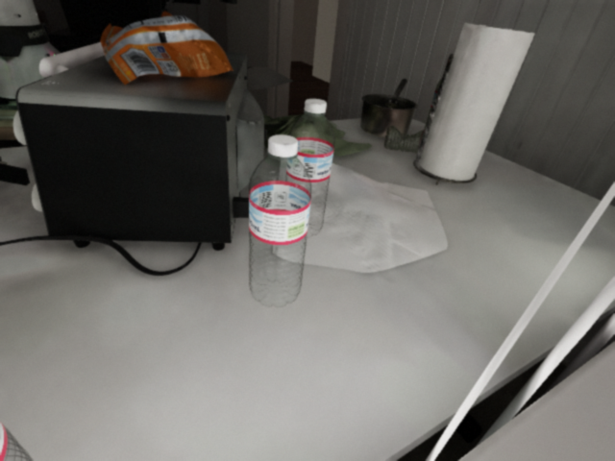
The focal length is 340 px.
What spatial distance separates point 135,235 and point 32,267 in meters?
0.127

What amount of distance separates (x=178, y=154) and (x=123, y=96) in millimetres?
75

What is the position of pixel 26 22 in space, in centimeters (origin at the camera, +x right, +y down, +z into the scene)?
(-58.4, -43.2, 70.9)

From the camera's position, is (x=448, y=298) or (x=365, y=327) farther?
(x=448, y=298)

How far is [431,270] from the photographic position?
0.486 meters

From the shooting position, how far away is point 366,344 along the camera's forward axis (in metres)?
0.372

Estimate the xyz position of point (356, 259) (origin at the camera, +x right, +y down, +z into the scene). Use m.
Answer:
(0.069, 0.042, 0.486)

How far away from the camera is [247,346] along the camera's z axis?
35.6 centimetres

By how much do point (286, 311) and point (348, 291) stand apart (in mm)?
86

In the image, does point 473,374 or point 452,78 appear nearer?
point 473,374

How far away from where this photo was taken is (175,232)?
17.32 inches

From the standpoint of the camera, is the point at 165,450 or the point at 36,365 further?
the point at 36,365

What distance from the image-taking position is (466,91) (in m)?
0.625

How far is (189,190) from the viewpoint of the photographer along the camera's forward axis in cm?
40.7

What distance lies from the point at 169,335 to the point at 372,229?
330mm

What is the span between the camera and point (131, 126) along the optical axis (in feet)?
1.179

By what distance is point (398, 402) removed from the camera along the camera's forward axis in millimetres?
320
